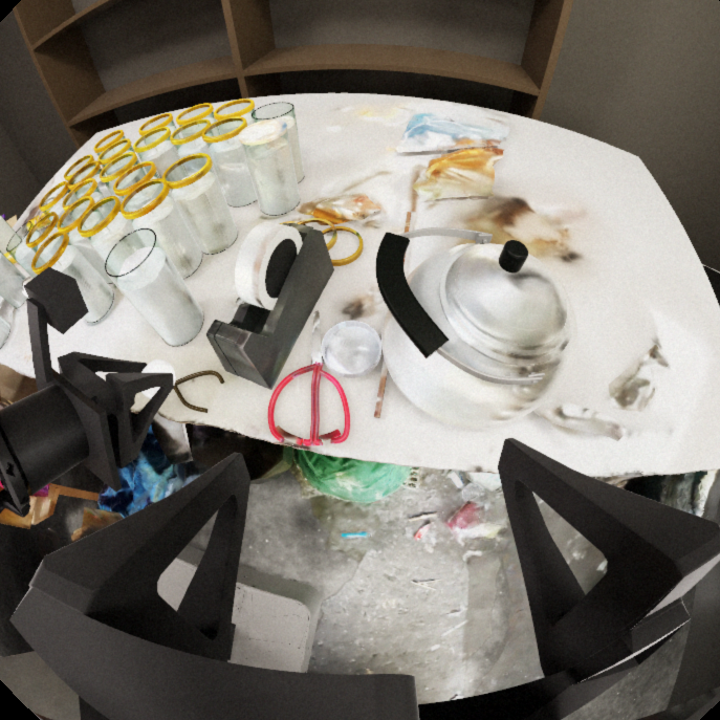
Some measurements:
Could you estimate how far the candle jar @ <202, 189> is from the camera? About 37.7 centimetres.
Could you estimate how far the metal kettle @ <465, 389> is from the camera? About 27.6 centimetres.
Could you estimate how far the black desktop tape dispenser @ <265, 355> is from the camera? About 35.2 centimetres.
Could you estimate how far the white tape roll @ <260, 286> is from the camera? About 31.7 centimetres.
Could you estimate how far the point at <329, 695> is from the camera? About 2.8 centimetres.
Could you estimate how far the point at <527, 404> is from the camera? About 27.7 centimetres.
